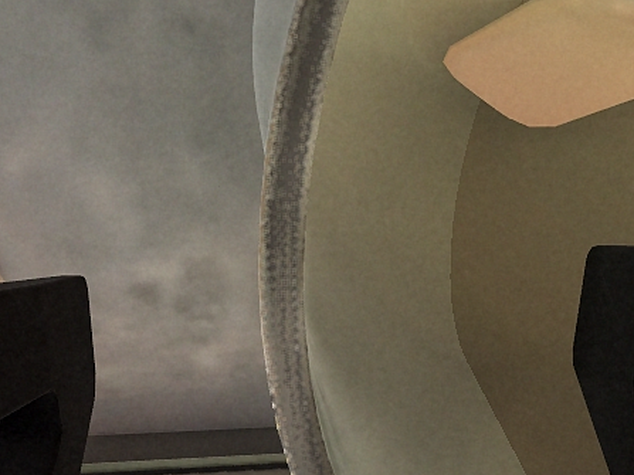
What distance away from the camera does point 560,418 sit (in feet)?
0.80

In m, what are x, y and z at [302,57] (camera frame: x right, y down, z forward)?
(-0.001, -0.018, 0.084)

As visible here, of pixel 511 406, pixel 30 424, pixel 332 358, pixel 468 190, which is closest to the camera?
pixel 30 424

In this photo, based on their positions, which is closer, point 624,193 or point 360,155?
point 360,155

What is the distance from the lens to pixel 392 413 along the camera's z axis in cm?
19.2

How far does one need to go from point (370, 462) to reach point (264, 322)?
6.7cm

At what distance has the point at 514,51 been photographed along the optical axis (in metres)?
0.27

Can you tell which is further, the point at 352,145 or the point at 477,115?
the point at 477,115

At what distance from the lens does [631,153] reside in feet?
1.00

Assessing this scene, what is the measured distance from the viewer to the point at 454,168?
30.0 centimetres

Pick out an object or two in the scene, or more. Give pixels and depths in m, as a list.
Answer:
- black baking tray [248,448]: 0.347 m
- spatula [583,48]: 0.249 m

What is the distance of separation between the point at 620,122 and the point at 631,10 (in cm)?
8.7

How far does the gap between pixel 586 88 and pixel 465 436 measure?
4.78 inches

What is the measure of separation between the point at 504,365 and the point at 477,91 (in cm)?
9.8

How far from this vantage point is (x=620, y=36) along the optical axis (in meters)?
0.24

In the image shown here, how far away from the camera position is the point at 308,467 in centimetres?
10.6

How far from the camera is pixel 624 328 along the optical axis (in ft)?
0.26

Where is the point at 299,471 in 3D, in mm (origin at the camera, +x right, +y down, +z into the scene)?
(-2, 30, 106)
